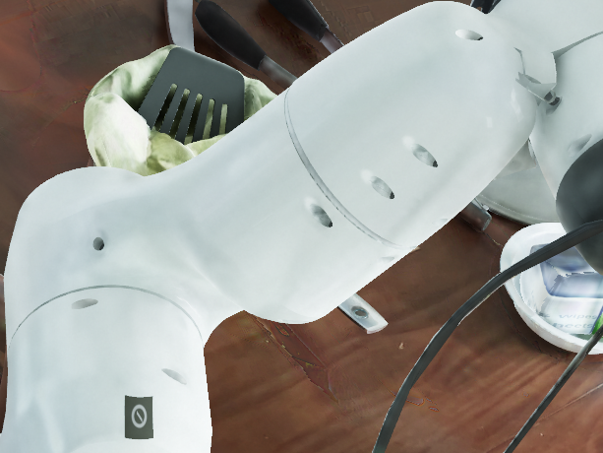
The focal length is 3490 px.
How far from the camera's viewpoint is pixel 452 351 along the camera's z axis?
2.653 meters

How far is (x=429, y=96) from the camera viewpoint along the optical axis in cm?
179.9

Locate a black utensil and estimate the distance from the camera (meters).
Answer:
(230, 31), 2.806 meters

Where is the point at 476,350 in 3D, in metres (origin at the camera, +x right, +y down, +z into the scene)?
(0.133, 0.094, 2.663)

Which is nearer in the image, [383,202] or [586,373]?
[383,202]

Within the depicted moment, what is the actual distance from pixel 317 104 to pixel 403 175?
0.198 ft

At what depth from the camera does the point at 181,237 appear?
187.6 centimetres

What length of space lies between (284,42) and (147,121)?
0.936ft

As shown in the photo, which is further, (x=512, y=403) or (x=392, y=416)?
(x=512, y=403)

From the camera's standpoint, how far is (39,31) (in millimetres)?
2773

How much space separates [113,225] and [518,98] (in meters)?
0.249

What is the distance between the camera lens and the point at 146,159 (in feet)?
8.377

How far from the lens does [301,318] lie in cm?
188.0

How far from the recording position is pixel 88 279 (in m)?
1.921

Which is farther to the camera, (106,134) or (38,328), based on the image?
(106,134)

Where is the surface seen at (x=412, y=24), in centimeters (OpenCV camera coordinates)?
(5.8, -10.5, 181.8)

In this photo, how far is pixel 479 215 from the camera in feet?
9.030

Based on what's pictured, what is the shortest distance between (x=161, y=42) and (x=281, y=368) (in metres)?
0.356
